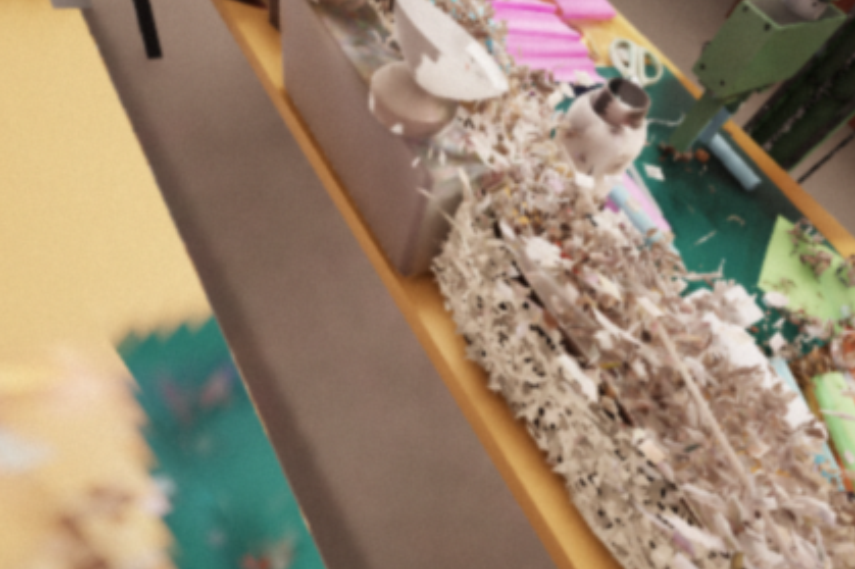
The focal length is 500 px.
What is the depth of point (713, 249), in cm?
54.9
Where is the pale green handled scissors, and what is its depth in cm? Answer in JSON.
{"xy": [637, 64], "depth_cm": 71.1}
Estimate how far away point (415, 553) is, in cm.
97.3
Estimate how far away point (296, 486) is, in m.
0.976
